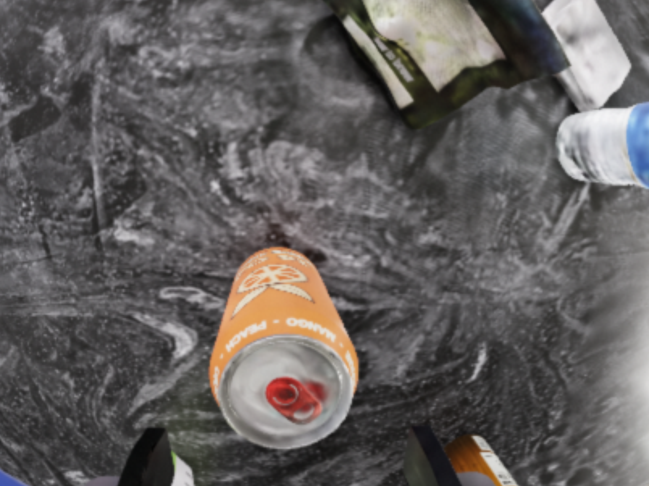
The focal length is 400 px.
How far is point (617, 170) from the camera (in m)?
0.219
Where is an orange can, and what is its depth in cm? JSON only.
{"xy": [283, 359], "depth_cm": 15.4}
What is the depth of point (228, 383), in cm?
15.9
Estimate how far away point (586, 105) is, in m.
0.260
